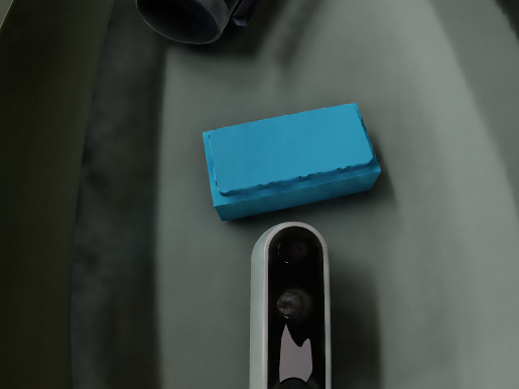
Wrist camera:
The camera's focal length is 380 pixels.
The blue block: how wide? No need to be exact.
4 centimetres.
In the real world, how long is the blue block? No need to be exact.
6 centimetres.
